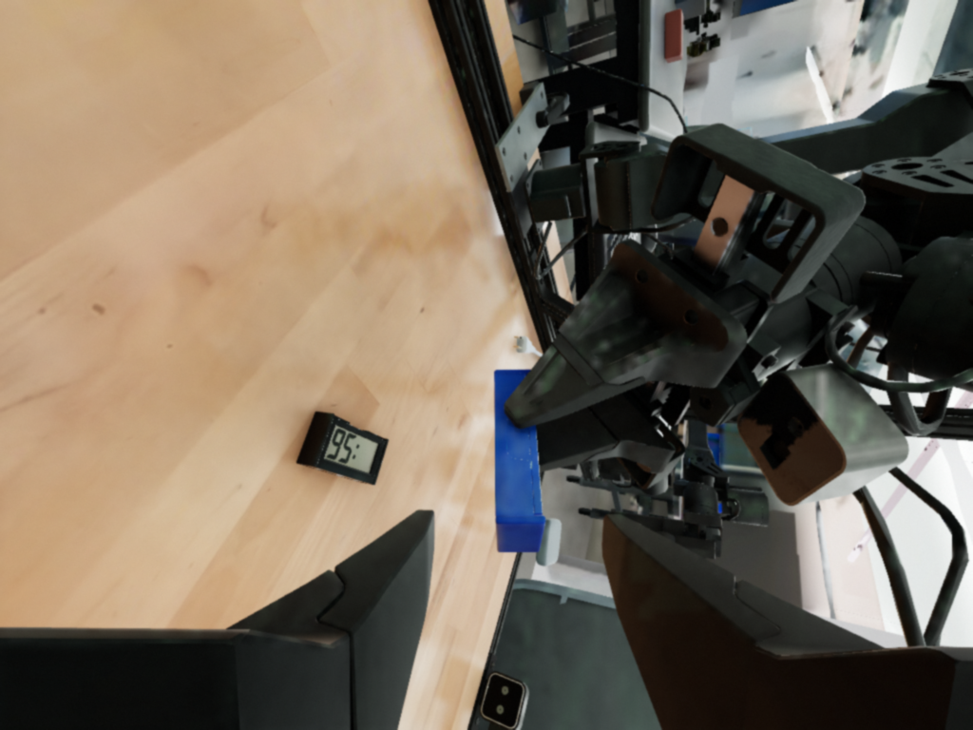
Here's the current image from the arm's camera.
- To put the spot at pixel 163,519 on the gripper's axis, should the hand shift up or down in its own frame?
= down
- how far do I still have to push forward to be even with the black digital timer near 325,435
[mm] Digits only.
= 155
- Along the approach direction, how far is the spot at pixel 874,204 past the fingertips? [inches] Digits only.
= 5.3
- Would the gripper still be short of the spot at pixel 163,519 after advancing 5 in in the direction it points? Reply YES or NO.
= NO
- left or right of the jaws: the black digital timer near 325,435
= left
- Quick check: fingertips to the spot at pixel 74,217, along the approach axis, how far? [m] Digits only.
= 0.075
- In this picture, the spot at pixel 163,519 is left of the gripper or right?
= left
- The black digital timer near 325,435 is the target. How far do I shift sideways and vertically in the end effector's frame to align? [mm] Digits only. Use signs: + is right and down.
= -107, 25
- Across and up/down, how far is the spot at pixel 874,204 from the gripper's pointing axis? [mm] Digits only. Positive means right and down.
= 189, -105
